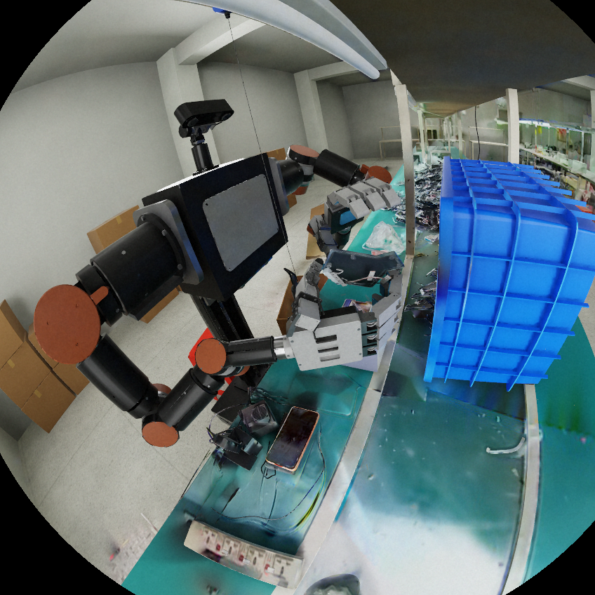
The actual distance between the black plate @ (340, 262) and the beige power strip @ (228, 547) is close to 64.6 cm.
The camera's distance to the black charger @ (248, 460) is greater than its distance to the beige power strip @ (228, 547) by 17.7 cm.
The depth of the pale upright post @ (410, 182) is 87.1 cm.
The camera's distance to the blue crate @ (513, 262) comes out to 29.2 cm.
Measured in 3D, the distance from the pale upright post @ (410, 182) to the black charger @ (248, 460) is 109.3 cm.
The image puts the black plate @ (340, 262) at a depth of 45.6 cm.
Of the black power supply @ (255, 415) and the surface at (477, 337), the camera is farther from the black power supply @ (255, 415).
The camera's distance to the phone @ (299, 424) comes out to 54.7 cm.
